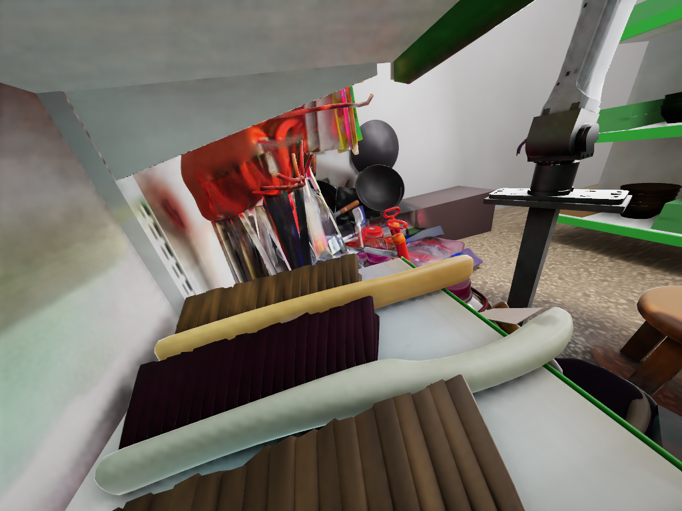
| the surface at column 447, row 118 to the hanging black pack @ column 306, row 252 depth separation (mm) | 1157 |
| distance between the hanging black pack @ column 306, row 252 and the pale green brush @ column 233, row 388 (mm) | 236 |
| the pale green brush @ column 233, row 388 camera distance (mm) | 143 |
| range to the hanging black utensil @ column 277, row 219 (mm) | 333 |
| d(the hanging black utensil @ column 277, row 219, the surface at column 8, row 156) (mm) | 229 |
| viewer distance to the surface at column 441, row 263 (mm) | 226 |
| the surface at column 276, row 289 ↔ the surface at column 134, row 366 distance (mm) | 134 |
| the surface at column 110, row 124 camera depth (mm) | 179 |
